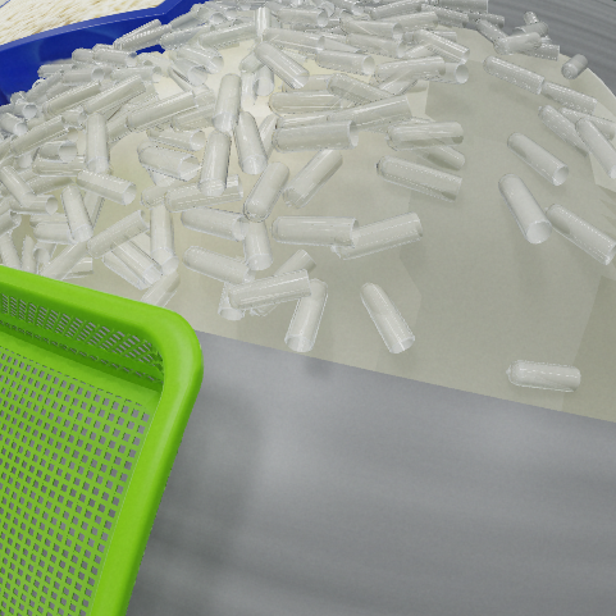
### Depth to the spot at pixel column 592, row 274, please. Roughly is fine.
The camera is separated from the spot at pixel column 592, row 274 by 21 cm.

### Depth to the green basket near column 170, row 331, please. Roughly is fine.
The camera is separated from the green basket near column 170, row 331 by 19 cm.

### Depth to the spot at pixel column 167, row 474, please. Roughly is fine.
The camera is separated from the spot at pixel column 167, row 474 by 16 cm.

